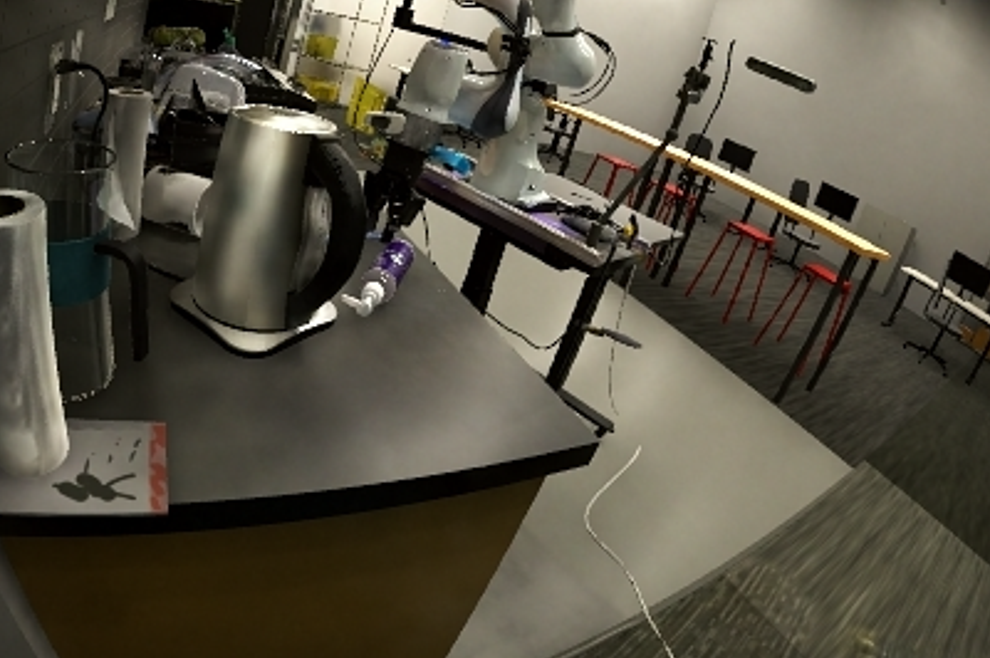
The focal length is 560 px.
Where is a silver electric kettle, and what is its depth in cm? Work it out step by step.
Position in the image: (283, 278)
Edges: (263, 333), (307, 113)
Apparent size = sqrt((307 - 263)**2 + (333 - 113)**2) = 224 px
Physical size ~ 23.7 cm
Distance from the camera = focal length * physical size / apparent size = 560 * 23.7 / 224 = 59.2 cm
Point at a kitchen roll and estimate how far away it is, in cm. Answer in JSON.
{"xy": [13, 374], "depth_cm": 28.6}
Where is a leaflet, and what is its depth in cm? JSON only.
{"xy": [105, 481], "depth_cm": 34.9}
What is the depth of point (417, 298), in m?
0.807
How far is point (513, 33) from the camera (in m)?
0.890
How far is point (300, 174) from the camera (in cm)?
53.7
